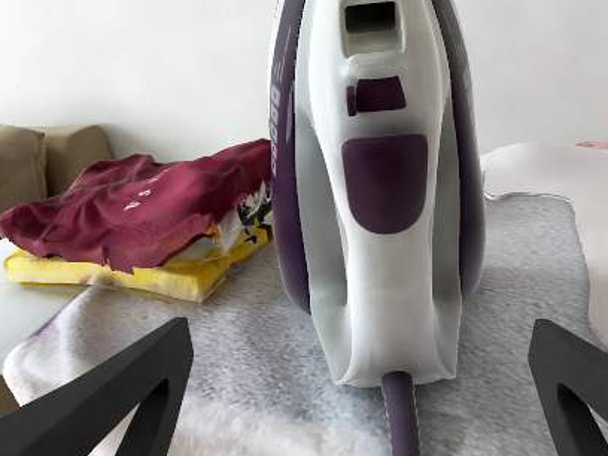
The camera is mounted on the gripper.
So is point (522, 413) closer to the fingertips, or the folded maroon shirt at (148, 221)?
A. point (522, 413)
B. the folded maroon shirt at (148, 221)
A
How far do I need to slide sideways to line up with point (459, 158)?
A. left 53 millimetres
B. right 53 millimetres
B
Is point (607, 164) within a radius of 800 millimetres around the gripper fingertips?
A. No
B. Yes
B
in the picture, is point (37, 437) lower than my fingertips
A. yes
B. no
A
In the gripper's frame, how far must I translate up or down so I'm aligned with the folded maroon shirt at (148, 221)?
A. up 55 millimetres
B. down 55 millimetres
B
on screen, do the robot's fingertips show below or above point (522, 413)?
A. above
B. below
A
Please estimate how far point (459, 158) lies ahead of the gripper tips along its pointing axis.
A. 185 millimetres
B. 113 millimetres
B
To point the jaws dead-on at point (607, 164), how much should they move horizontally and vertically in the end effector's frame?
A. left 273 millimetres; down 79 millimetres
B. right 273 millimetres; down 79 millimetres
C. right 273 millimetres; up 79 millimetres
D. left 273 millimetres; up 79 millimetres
B
